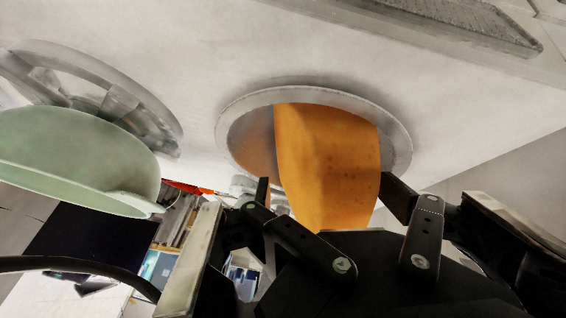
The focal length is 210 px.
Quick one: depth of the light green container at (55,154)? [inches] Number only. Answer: 4.7
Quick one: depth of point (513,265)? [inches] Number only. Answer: 3.4
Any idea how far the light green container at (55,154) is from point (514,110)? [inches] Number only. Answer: 10.1
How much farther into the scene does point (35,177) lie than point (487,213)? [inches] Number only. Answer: 3.4
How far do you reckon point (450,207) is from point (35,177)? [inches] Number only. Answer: 12.4
